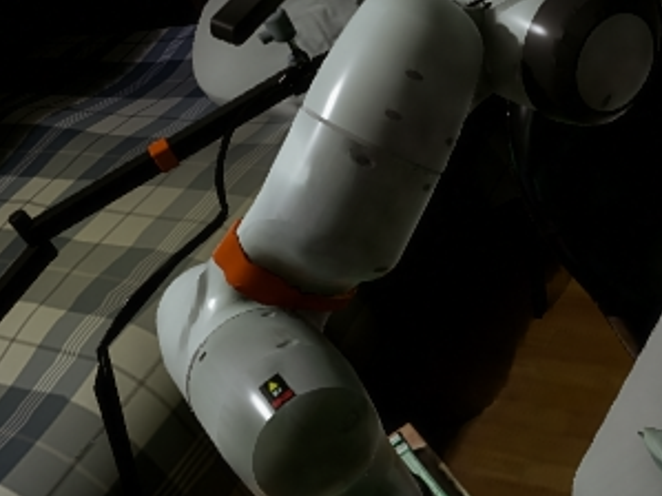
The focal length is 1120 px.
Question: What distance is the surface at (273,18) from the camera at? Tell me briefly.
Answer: Close to 1.28 m.

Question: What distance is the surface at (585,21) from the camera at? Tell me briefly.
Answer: Close to 0.73 m.

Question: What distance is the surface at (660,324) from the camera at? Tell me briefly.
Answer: Close to 1.23 m.

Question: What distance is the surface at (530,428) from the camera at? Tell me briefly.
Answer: Close to 2.19 m.

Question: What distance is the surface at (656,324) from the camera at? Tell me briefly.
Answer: Close to 1.28 m.

